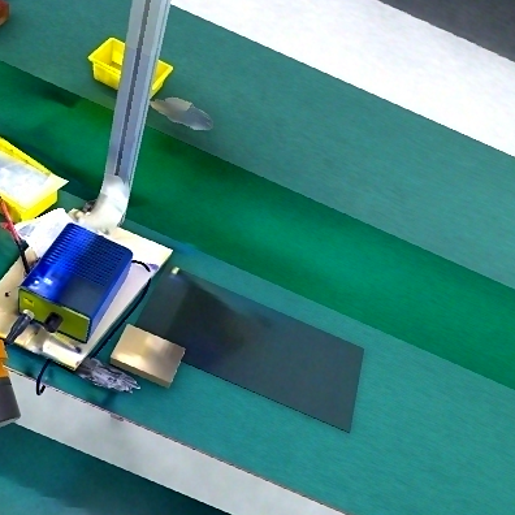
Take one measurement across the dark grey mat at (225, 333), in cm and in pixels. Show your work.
True span ≈ 40.0 cm
Endpoints: (147, 300), (357, 391)
Span in the image = √((357 − 147)² + (391 − 300)²) = 229 px
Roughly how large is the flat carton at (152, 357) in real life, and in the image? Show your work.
True span ≈ 10.3 cm
Endpoints: (117, 342), (176, 368)
Span in the image = √((176 − 117)² + (368 − 342)²) = 64 px
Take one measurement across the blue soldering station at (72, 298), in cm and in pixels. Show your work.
True span ≈ 12.6 cm
Endpoints: (30, 273), (102, 316)
Span in the image = √((102 − 30)² + (316 − 273)²) = 84 px
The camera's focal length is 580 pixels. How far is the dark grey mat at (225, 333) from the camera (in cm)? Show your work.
Distance = focal length × true span / span in the image = 580 × 40.0 / 229 = 101.3 cm
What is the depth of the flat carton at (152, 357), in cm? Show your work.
Distance = focal length × true span / span in the image = 580 × 10.3 / 64 = 93.3 cm
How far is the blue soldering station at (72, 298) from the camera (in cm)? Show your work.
Distance = focal length × true span / span in the image = 580 × 12.6 / 84 = 87.0 cm
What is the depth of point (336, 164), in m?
1.383
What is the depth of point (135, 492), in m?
1.150
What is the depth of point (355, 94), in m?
1.597
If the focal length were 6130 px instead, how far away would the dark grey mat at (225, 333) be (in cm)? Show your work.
Distance = focal length × true span / span in the image = 6130 × 40.0 / 229 = 1070.7 cm
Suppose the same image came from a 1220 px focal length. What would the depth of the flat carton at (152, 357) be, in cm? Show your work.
Distance = focal length × true span / span in the image = 1220 × 10.3 / 64 = 196.3 cm
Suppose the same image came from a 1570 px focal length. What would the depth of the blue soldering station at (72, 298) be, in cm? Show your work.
Distance = focal length × true span / span in the image = 1570 × 12.6 / 84 = 235.5 cm
